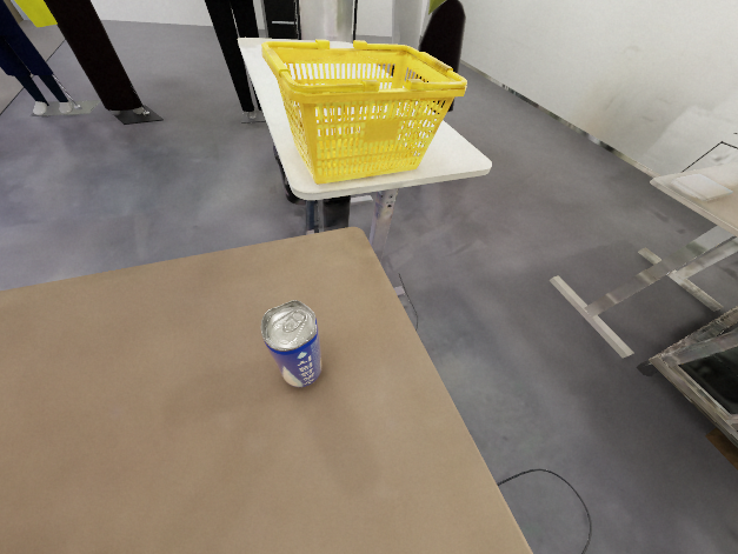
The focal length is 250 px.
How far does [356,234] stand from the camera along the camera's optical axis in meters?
0.505

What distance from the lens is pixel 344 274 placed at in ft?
1.454

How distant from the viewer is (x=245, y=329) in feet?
1.193

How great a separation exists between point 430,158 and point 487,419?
1.131 meters

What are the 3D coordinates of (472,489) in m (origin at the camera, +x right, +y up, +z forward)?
(0.116, -0.238, 0.287)

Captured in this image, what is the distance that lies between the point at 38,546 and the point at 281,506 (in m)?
0.209

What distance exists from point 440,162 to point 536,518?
4.340 ft

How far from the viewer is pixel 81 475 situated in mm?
254

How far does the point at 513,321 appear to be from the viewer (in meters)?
1.483

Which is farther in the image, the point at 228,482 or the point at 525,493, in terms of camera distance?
the point at 525,493

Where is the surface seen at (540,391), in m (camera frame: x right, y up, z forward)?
(0.843, -0.561, 1.260)

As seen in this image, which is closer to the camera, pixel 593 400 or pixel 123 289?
pixel 123 289

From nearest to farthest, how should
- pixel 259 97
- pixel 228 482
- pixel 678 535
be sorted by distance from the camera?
pixel 228 482 < pixel 259 97 < pixel 678 535

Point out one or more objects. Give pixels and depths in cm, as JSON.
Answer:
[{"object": "yellow shopping basket", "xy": [372, 145], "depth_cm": 52.5}, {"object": "drink can", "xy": [299, 345], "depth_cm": 22.5}]

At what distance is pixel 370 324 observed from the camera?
39.3 centimetres

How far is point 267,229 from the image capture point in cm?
168.3

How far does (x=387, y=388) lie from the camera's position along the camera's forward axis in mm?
339

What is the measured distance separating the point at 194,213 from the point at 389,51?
1.644 metres
